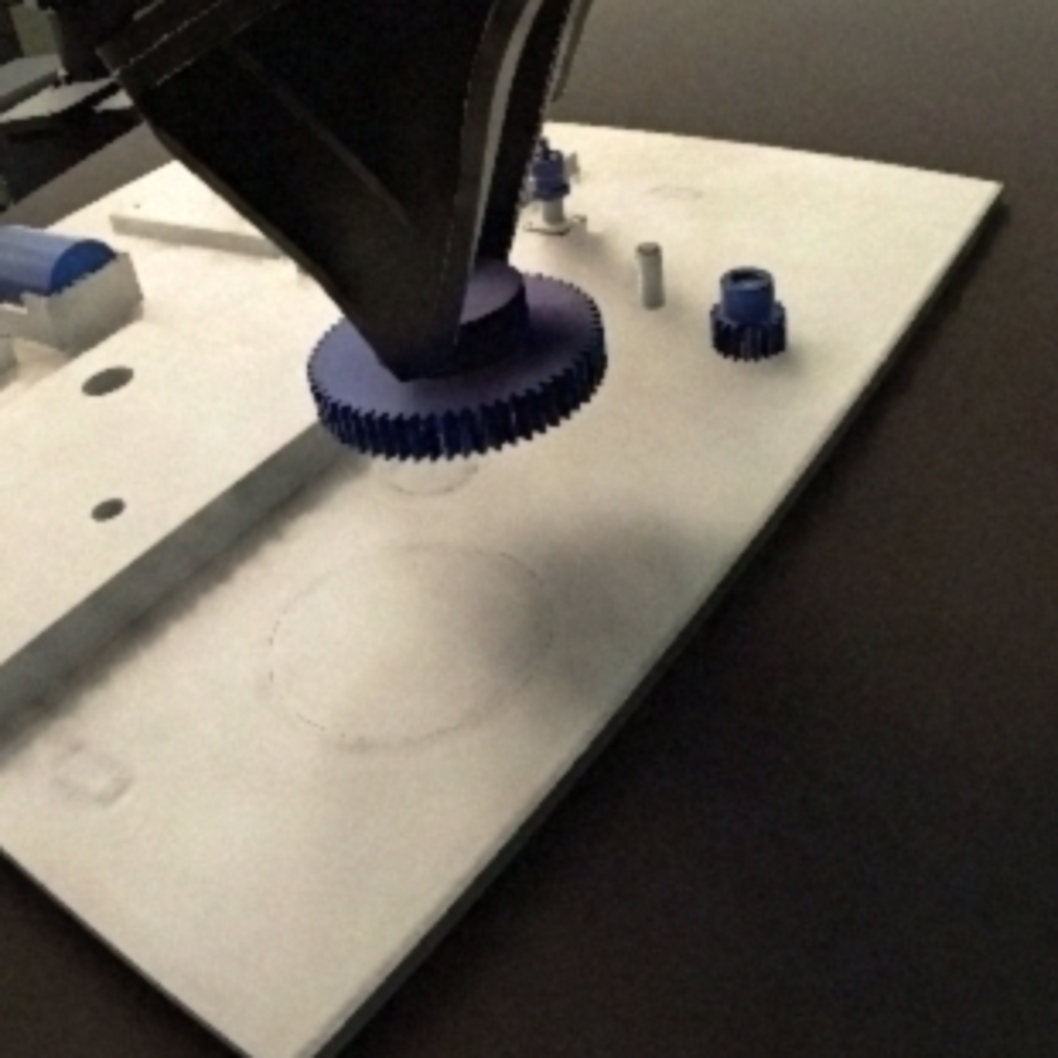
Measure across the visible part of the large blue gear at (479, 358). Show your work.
Physical size ≈ 6.2 cm
Edge pixels: (324, 428), (597, 306)
Size in pixels = √((597 - 324)² + (428 - 306)²) = 299 px
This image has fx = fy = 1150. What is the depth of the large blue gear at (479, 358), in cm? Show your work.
Depth = focal length × physical size / size in pixels = 1150 × 6.2 / 299 = 23.8 cm
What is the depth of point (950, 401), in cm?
28.6
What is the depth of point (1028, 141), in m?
0.419
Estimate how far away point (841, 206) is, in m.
0.377
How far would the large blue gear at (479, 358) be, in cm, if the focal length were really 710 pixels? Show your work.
Depth = focal length × physical size / size in pixels = 710 × 6.2 / 299 = 14.7 cm
